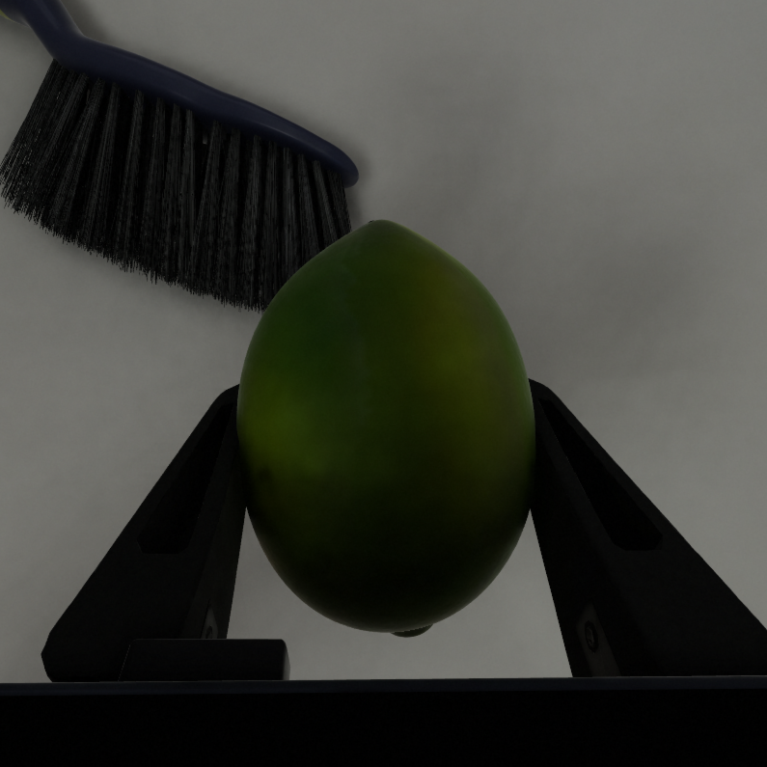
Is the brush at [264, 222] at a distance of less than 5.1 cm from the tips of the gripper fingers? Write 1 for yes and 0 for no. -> 0
